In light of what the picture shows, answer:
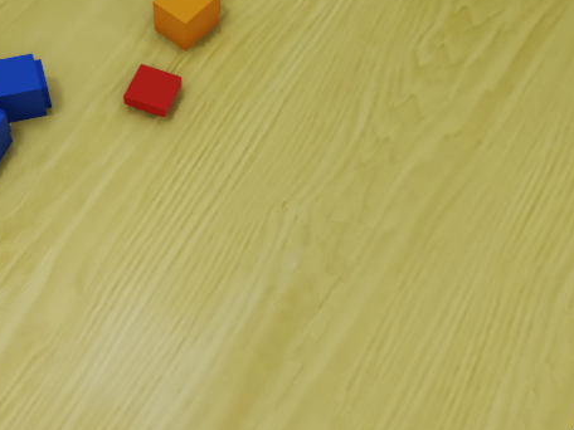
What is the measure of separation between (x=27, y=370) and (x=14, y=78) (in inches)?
8.04

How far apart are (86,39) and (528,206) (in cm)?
34.8

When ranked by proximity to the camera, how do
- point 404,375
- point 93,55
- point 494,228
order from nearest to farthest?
point 404,375 → point 494,228 → point 93,55

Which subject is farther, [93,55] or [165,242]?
[93,55]

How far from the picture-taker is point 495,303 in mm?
656

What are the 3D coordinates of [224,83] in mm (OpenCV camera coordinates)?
(-46, -97, 731)

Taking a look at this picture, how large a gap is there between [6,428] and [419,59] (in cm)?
40.2

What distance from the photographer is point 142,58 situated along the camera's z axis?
0.737 meters

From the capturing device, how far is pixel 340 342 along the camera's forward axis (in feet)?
2.080

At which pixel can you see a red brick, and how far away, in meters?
(160, 96), 0.704 meters

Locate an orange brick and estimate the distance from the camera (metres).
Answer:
(194, 14), 0.721 metres

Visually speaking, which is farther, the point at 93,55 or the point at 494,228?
the point at 93,55

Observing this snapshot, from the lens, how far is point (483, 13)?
0.785 meters

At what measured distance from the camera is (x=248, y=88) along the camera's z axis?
730 millimetres

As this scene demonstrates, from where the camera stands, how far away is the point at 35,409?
1.960 ft

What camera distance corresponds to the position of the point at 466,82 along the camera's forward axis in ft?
2.457

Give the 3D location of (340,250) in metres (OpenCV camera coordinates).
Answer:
(0.036, 0.024, 0.668)

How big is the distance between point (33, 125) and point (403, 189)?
0.872ft

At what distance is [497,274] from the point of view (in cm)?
66.7
